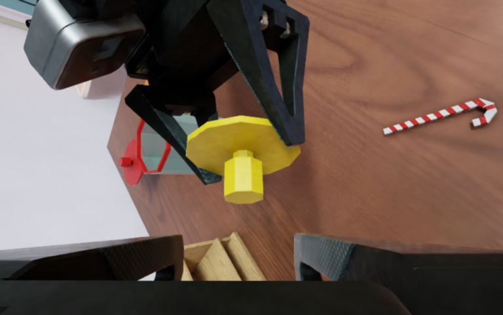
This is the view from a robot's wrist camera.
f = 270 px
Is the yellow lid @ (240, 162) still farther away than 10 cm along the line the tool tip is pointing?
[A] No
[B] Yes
A
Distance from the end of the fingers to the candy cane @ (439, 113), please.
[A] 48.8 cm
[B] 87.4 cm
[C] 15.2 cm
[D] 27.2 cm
D
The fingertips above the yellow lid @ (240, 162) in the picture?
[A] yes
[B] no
B
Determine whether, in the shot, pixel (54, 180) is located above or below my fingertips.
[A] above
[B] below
A
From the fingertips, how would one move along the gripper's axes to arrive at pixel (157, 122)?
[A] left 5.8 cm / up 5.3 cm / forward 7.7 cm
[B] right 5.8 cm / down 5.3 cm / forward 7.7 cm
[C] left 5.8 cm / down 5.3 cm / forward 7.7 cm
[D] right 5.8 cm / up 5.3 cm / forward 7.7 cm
A
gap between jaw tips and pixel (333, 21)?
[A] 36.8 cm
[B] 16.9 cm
A
